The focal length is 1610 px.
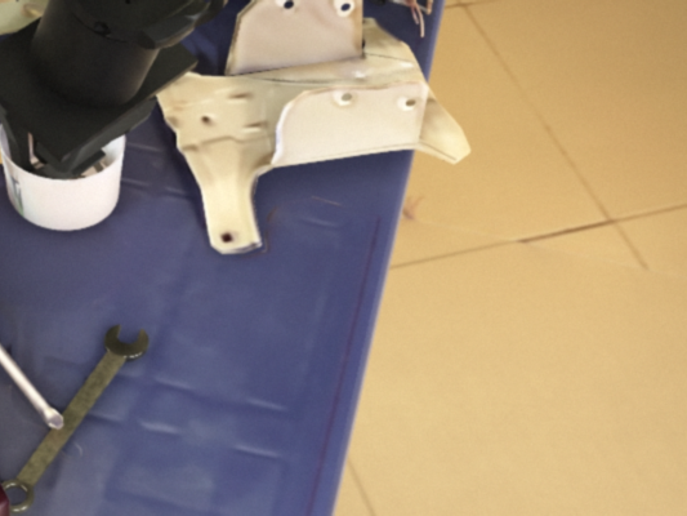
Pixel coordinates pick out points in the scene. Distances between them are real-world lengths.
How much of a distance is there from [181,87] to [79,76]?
0.534ft

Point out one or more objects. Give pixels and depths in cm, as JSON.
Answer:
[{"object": "beige metal bracket", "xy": [257, 112], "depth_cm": 90.8}, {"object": "metal wrench", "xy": [36, 466], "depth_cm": 74.8}]

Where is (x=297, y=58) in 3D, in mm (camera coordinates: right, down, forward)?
(-27, -116, 937)

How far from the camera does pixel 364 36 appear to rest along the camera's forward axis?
3.198 feet

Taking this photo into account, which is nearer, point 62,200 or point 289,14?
point 62,200

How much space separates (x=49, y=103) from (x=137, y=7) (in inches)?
2.79

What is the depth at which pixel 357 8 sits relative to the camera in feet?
3.04

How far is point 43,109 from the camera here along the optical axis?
0.77 meters

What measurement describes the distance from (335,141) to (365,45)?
0.10 metres

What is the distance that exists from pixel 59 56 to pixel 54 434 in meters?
0.18

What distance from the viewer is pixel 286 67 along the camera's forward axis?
939 mm

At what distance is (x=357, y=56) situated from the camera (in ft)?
3.12

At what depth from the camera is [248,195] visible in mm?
872

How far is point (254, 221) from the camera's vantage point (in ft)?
2.84

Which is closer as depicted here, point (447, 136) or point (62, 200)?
point (62, 200)

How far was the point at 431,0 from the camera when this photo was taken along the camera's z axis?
3.310 ft

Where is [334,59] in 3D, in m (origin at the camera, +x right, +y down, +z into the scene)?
(-0.005, -0.117, 0.947)
